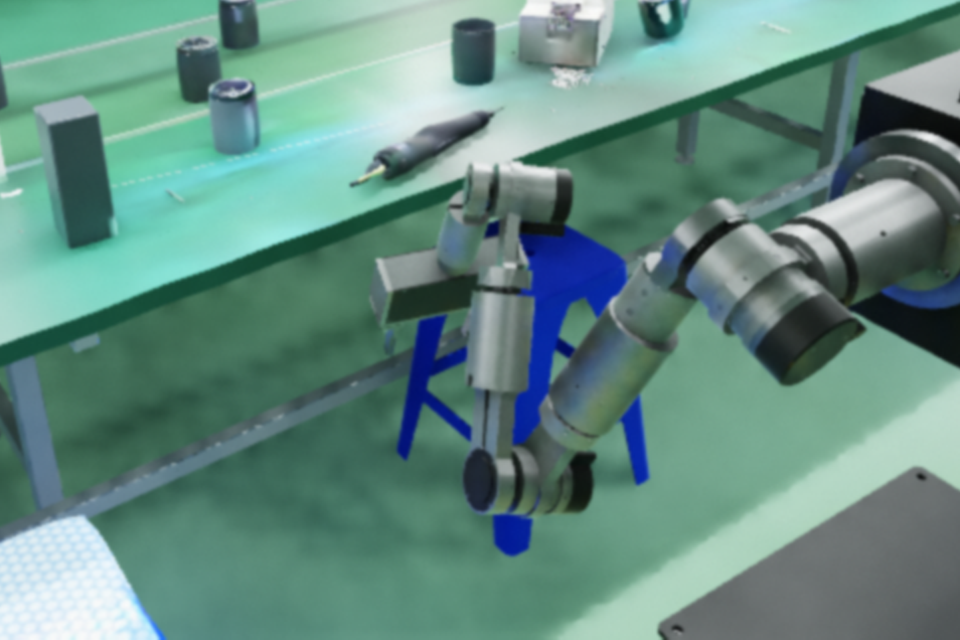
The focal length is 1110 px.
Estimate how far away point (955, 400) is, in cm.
217.7
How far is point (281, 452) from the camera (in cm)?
213.2
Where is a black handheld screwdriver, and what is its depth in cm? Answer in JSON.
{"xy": [460, 128], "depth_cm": 156.2}
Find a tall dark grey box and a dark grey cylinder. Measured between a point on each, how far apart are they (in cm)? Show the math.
Tall dark grey box: pixel (78, 177), depth ≈ 132.9 cm
Dark grey cylinder: pixel (193, 66), depth ≈ 174.9 cm
Offset in the image plane ≈ 18.8 cm
Depth offset = 174.9 - 132.9 = 42.0 cm
Straight-line distance = sqrt(offset in the image plane^2 + depth offset^2) = sqrt(18.8^2 + 42.0^2) = 46.0 cm
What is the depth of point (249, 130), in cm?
157.0
